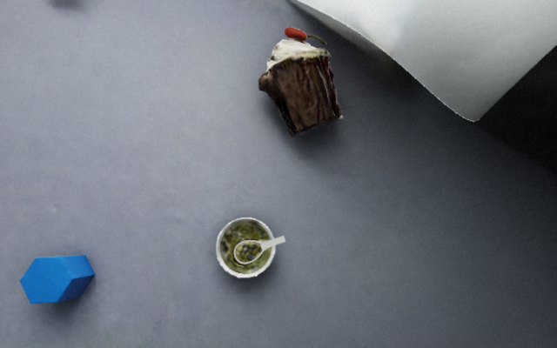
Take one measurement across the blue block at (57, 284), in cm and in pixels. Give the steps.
Actual span ≈ 2.9 cm
Opposite edges: (56, 256), (59, 301)
Apparent span = √((59 − 56)² + (301 − 256)²) = 45 px
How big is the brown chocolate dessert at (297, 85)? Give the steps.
Actual span ≈ 8.1 cm
Opposite edges: (285, 27), (307, 133)
Apparent span = √((307 − 285)² + (133 − 27)²) = 108 px
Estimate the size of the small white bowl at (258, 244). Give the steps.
Actual span ≈ 4.3 cm
Opposite edges: (228, 273), (262, 222)
Apparent span = √((262 − 228)² + (273 − 222)²) = 61 px
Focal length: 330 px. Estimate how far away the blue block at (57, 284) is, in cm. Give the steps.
Distance = focal length × actual span / apparent span = 330 × 2.9 / 45 = 21.3 cm
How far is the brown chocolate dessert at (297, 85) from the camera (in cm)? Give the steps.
Distance = focal length × actual span / apparent span = 330 × 8.1 / 108 = 24.8 cm
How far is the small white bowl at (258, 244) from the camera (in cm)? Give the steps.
Distance = focal length × actual span / apparent span = 330 × 4.3 / 61 = 23.3 cm
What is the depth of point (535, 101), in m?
0.307
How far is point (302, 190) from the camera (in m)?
0.273
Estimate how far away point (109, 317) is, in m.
0.243
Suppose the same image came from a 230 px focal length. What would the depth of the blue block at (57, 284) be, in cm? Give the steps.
Distance = focal length × actual span / apparent span = 230 × 2.9 / 45 = 14.8 cm
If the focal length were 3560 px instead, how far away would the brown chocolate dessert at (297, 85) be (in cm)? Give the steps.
Distance = focal length × actual span / apparent span = 3560 × 8.1 / 108 = 267.0 cm
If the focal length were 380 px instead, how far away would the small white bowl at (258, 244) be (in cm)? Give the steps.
Distance = focal length × actual span / apparent span = 380 × 4.3 / 61 = 26.8 cm
